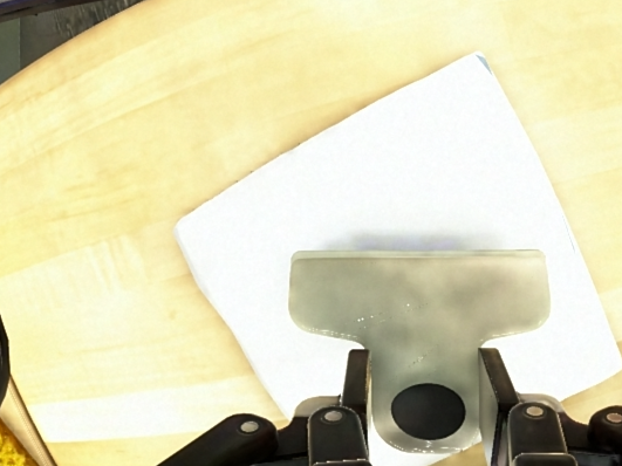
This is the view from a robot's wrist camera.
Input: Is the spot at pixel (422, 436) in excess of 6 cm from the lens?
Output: Yes.
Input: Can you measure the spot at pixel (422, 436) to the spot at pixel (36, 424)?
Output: 25.1 cm.
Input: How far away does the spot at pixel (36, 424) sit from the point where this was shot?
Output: 24.7 cm.
